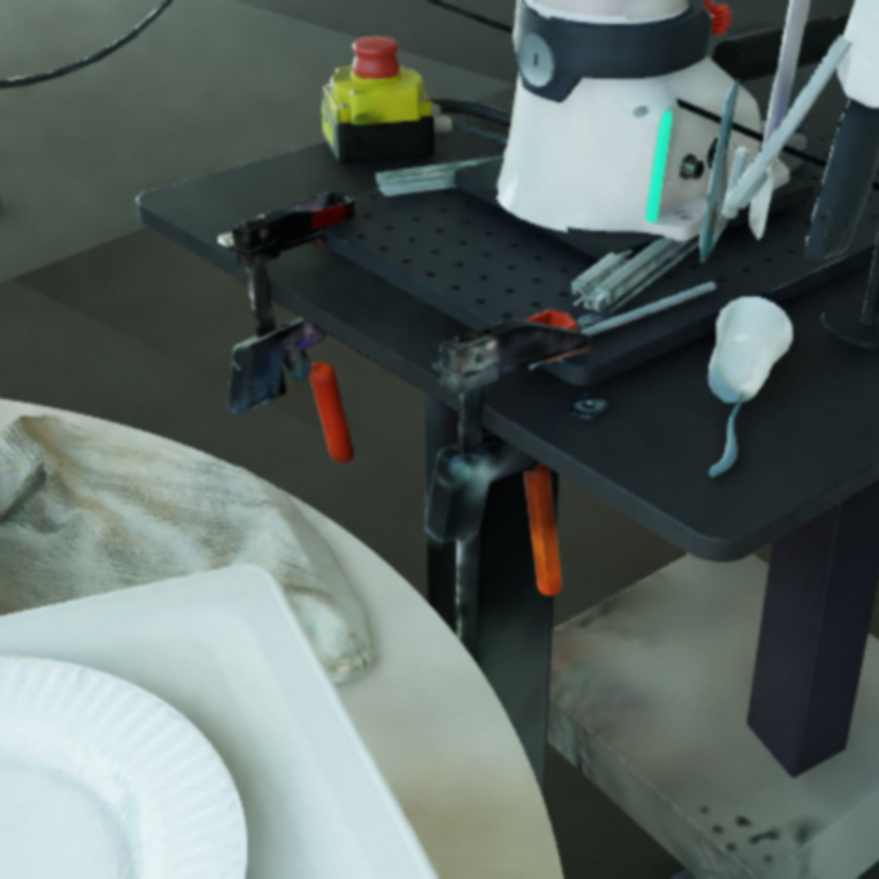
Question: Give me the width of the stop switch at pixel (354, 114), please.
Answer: 9.4 cm

